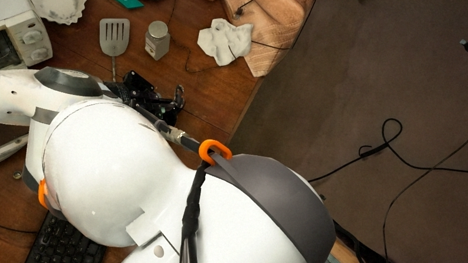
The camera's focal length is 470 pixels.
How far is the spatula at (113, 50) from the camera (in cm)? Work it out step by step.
Physical size: about 5.5 cm
Opposite edges: (102, 50), (125, 50)
Apparent size = 125 - 102 = 23 px
Depth = focal length * physical size / apparent size = 470 * 5.5 / 23 = 112.4 cm
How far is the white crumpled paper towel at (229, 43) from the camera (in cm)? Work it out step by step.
Physical size: about 12.9 cm
Opposite edges: (198, 37), (250, 47)
Apparent size = sqrt((250 - 198)^2 + (47 - 37)^2) = 53 px
Depth = focal length * physical size / apparent size = 470 * 12.9 / 53 = 114.4 cm
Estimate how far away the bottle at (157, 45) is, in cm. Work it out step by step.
Physical size: about 5.5 cm
Opposite edges: (145, 45), (169, 46)
Apparent size = sqrt((169 - 145)^2 + (46 - 45)^2) = 24 px
Depth = focal length * physical size / apparent size = 470 * 5.5 / 24 = 107.7 cm
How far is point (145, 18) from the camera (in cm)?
115.3
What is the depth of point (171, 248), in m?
0.323
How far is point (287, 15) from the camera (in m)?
1.195
